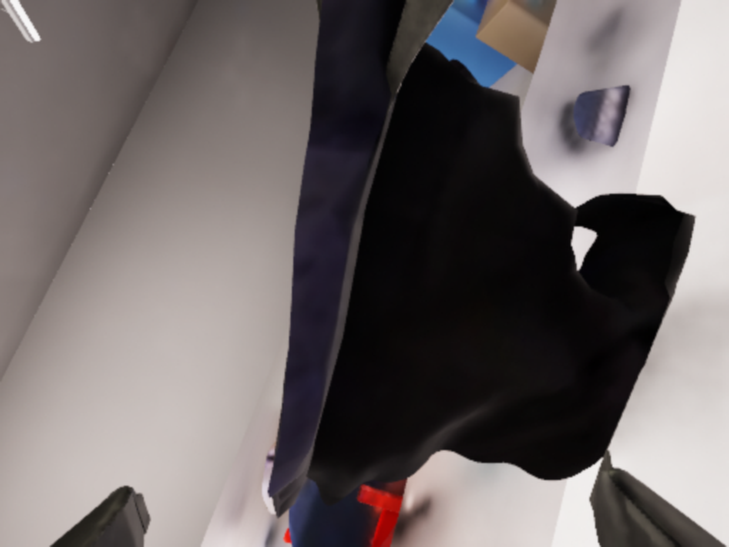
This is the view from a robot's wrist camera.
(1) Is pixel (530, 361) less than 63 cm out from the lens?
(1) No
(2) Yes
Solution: 2
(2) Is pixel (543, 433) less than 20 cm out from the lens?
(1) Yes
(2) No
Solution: 2
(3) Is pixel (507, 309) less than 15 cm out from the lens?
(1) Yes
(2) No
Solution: 2
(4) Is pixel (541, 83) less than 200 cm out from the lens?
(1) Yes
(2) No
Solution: 1
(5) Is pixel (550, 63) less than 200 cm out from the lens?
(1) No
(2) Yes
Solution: 2
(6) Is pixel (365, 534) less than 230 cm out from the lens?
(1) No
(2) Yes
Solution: 2
